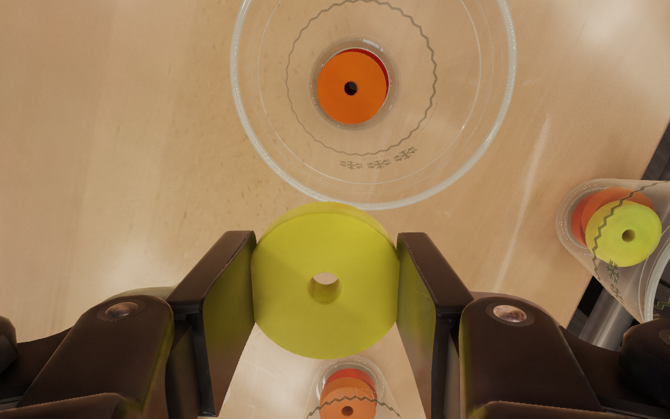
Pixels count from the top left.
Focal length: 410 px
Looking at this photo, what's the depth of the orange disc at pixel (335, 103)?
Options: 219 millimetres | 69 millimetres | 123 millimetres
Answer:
219 millimetres
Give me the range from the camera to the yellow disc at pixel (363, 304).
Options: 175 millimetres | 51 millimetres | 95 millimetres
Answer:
95 millimetres
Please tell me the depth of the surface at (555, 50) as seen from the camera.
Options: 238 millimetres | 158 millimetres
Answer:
238 millimetres
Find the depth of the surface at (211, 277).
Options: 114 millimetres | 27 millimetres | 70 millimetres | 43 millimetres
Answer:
70 millimetres
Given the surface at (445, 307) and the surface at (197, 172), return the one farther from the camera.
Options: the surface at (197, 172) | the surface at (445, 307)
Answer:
the surface at (197, 172)
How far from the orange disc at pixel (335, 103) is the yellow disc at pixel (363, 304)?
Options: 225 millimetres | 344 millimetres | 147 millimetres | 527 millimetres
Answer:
147 millimetres
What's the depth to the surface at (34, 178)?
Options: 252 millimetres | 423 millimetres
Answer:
252 millimetres
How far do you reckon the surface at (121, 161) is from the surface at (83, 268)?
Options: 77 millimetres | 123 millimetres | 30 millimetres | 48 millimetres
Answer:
77 millimetres
